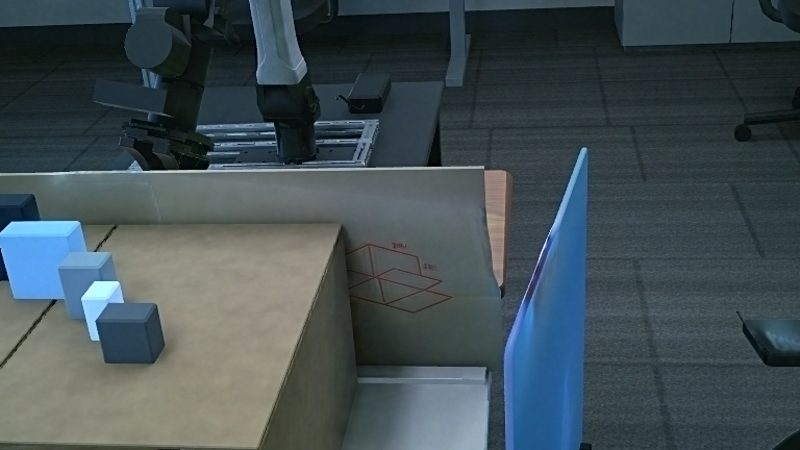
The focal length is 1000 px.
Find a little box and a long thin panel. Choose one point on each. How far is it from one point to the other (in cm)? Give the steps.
Little box: pixel (130, 333), depth ≈ 82.5 cm
Long thin panel: pixel (409, 316), depth ≈ 111.8 cm
Offset across the image ≈ 23.4 cm
Depth offset = 111.8 - 82.5 = 29.3 cm
Distance = √(offset across the image² + depth offset²) = √(23.4² + 29.3²) = 37.5 cm
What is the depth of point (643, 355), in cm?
229.0
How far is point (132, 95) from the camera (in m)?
1.085
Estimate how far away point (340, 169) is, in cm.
102.1
